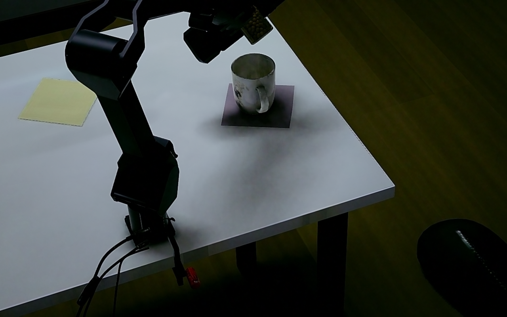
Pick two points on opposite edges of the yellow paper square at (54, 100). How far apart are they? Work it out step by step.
True size ≈ 11.9 cm
Endpoints: (30, 97), (92, 105)
Apparent size = √((92 - 30)² + (105 - 97)²) = 63 px
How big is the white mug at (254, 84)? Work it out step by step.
True size ≈ 10.6 cm
Endpoints: (252, 53), (256, 114)
Apparent size = √((256 - 252)² + (114 - 53)²) = 61 px
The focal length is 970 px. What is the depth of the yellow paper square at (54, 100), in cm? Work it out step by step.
Depth = focal length · true size / apparent size = 970 · 11.9 / 63 = 183.2 cm
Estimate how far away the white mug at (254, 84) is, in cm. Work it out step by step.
Depth = focal length · true size / apparent size = 970 · 10.6 / 61 = 168.6 cm
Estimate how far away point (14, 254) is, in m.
1.473
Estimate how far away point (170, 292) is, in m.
2.357
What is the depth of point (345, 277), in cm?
237.2
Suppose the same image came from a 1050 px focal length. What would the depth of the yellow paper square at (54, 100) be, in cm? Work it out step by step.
Depth = focal length · true size / apparent size = 1050 · 11.9 / 63 = 198.3 cm
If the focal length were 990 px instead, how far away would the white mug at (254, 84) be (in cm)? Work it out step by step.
Depth = focal length · true size / apparent size = 990 · 10.6 / 61 = 172.0 cm
